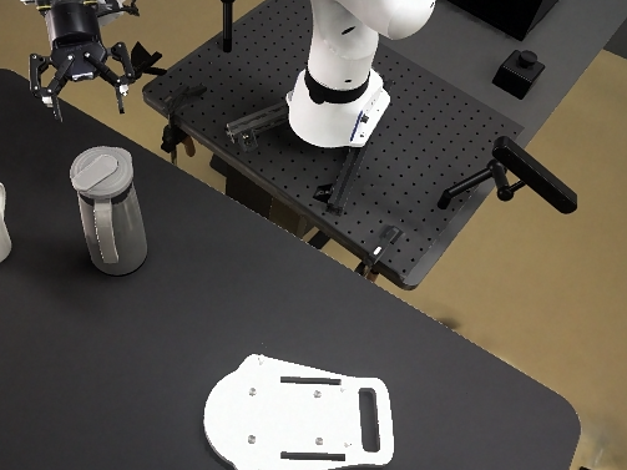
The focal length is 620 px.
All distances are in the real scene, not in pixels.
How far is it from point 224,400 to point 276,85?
694mm

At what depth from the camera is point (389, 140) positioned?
4.207ft

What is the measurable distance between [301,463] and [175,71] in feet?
2.728

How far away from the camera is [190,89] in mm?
1238

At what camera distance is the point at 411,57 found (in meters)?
1.452

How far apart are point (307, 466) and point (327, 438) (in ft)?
0.167

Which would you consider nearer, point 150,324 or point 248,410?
point 248,410

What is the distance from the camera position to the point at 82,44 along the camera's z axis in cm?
88.9

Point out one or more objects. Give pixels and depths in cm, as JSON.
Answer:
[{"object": "grey flask lid", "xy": [89, 176], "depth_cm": 84.0}, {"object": "silver flask", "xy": [114, 256], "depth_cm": 90.2}, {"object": "metal plate", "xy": [262, 424], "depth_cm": 91.6}]

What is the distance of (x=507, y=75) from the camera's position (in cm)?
140.8

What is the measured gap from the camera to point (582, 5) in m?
1.658

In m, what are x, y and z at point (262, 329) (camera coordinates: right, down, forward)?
(-0.085, 0.156, 1.016)

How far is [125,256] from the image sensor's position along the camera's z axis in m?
0.978

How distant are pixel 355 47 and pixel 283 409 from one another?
0.584 m

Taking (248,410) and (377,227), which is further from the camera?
(377,227)

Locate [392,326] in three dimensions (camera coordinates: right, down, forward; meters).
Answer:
(0.131, 0.153, 1.057)

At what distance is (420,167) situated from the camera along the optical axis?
125.6cm

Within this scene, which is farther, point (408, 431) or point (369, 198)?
point (369, 198)
